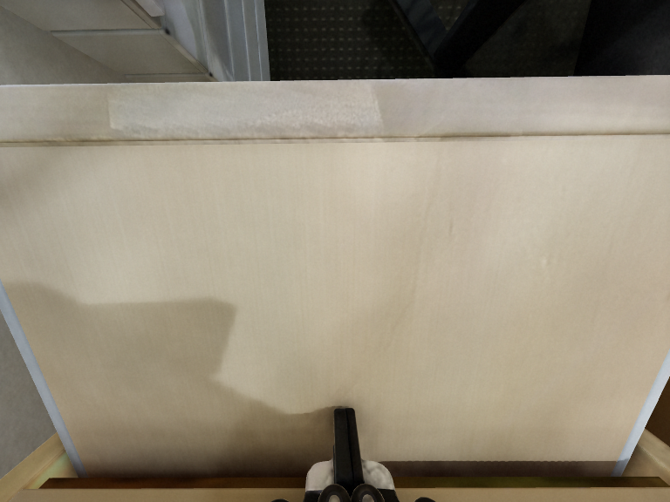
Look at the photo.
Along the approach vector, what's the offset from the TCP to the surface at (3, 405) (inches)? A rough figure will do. 2 inches.
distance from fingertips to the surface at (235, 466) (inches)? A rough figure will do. 3 inches.
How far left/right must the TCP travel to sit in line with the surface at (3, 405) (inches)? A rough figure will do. Left by 11 inches.
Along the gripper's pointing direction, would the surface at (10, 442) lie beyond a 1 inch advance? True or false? True.
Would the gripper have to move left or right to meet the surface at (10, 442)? Left.
